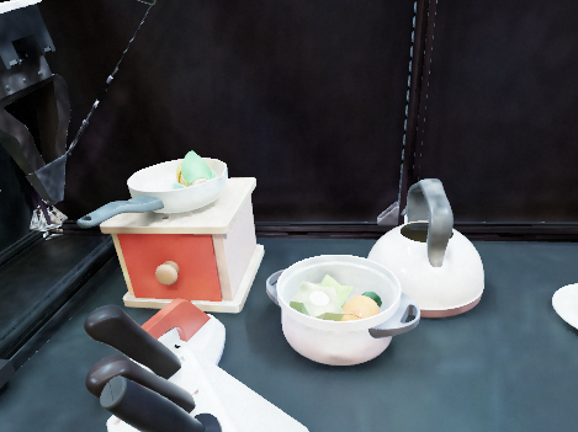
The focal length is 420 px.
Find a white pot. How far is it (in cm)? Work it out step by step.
Pixel: (369, 337)
Edge pixels: (284, 334), (398, 280)
Size in pixels = sqrt((398 - 284)**2 + (334 - 280)**2) = 126 px
True size ~ 11.9 cm
Distance = focal length * true size / size in pixels = 420 * 11.9 / 126 = 39.7 cm
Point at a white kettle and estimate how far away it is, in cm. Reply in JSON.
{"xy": [435, 250], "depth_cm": 40.9}
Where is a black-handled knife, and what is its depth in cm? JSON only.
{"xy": [120, 324], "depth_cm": 19.6}
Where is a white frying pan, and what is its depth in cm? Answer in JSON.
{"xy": [157, 179], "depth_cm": 53.0}
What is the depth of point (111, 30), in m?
0.569
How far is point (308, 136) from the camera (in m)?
0.571
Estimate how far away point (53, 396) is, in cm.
40.2
